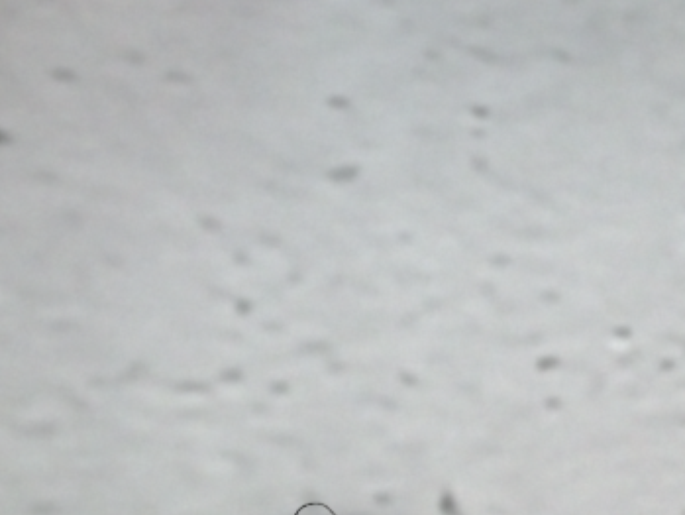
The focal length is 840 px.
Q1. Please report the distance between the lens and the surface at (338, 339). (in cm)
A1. 12.4

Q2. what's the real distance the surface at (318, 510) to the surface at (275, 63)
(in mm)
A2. 66

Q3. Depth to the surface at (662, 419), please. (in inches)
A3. 5.0

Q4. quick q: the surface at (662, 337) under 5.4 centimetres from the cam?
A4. Nope

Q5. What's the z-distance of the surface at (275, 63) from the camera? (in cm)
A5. 13.0

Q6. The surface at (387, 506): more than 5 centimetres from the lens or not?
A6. Yep

